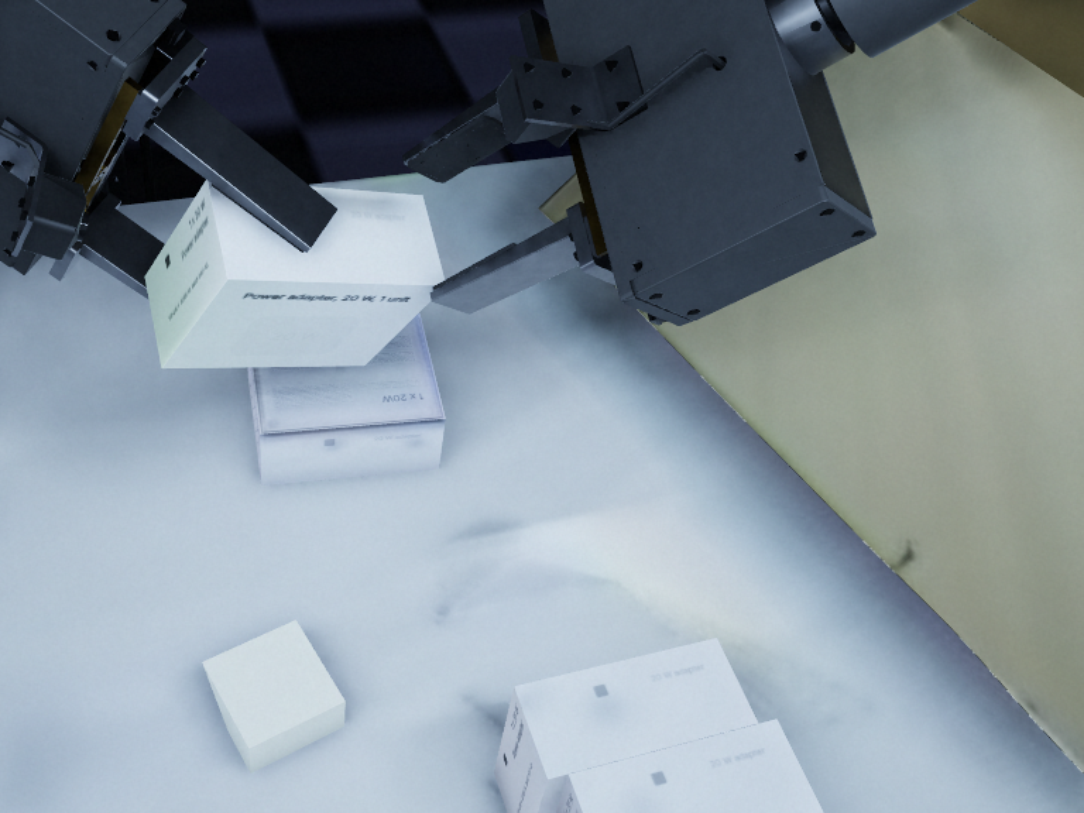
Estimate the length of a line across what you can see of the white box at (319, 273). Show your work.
True span ≈ 12.6 cm
Endpoints: (146, 273), (442, 273)
Span in the image = 442 - 146 = 296 px
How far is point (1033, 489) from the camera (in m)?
0.639
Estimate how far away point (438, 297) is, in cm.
51.9
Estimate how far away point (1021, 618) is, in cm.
62.2
